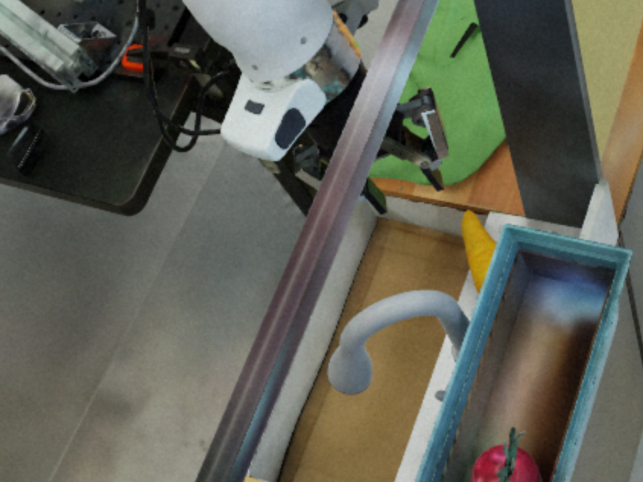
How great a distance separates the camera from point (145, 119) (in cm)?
102.0

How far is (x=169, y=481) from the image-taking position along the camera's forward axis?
1.623 m

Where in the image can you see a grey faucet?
[356,379]

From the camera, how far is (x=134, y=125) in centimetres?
102.2

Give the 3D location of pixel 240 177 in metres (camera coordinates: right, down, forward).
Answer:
(-0.151, -0.119, 1.845)

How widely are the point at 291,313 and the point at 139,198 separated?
1.894ft

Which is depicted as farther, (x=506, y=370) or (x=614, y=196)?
(x=614, y=196)

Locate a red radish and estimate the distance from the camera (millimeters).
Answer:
(499, 466), 718 millimeters

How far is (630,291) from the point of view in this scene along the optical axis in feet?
3.501

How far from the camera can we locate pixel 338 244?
46.3cm

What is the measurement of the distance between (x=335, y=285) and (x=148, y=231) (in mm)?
870

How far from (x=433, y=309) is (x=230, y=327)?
992 mm

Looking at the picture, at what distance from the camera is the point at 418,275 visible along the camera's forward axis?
109.5 centimetres

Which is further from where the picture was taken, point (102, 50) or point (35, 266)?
point (35, 266)

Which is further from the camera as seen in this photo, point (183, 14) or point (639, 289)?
point (639, 289)

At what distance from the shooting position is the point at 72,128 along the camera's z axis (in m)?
1.050

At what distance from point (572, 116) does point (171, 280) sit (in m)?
1.136

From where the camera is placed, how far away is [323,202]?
1.520 ft

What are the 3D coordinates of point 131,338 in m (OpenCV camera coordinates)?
(-0.342, 0.175, 1.770)
